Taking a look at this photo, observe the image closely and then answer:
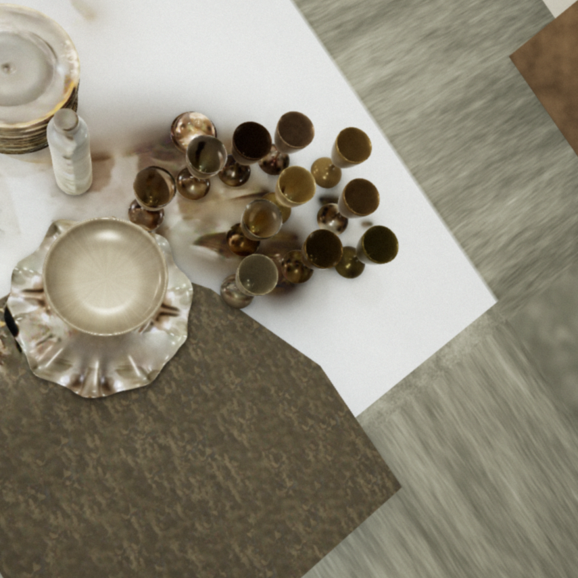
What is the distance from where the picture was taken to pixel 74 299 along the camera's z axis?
110.1cm

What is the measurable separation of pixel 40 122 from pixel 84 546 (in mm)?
876

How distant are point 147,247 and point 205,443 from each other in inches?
19.74

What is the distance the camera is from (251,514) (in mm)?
1414

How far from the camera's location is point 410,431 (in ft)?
5.16

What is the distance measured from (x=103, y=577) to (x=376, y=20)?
61.76 inches

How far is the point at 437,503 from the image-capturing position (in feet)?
5.12

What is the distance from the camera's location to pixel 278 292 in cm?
153.4

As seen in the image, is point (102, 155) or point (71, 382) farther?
point (102, 155)

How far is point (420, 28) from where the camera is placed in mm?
1824

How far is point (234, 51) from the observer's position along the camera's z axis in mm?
1623

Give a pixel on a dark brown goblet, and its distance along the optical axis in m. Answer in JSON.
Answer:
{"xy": [156, 188], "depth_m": 1.372}

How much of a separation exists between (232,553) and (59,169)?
35.49 inches

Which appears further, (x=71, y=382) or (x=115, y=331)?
(x=71, y=382)

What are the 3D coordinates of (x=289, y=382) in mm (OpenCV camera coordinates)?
(1, 222, 1499)

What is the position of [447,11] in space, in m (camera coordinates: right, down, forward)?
(0.470, -0.821, 1.868)

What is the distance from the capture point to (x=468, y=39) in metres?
1.87

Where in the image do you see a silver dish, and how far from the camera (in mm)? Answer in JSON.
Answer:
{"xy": [88, 301], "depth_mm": 1110}
